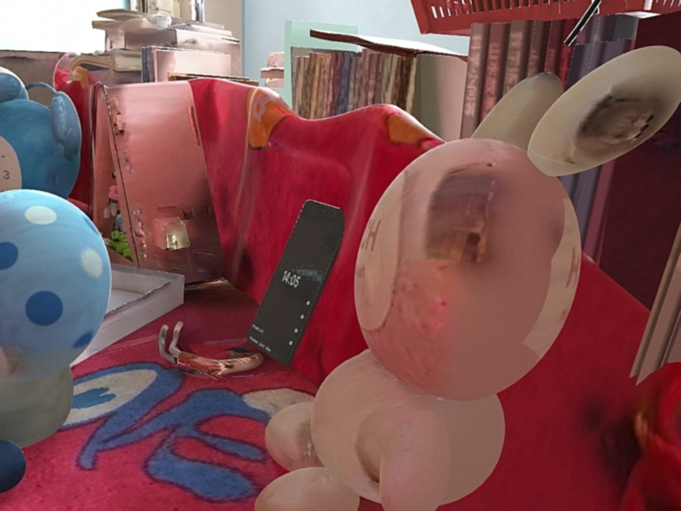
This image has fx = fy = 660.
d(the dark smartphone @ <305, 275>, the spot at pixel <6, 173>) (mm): 534
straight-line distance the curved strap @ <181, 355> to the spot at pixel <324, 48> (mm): 406
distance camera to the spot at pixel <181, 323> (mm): 654
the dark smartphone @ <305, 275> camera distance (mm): 593
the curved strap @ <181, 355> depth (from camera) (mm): 548
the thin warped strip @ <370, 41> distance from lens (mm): 640
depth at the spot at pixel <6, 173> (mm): 894
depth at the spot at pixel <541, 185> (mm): 325
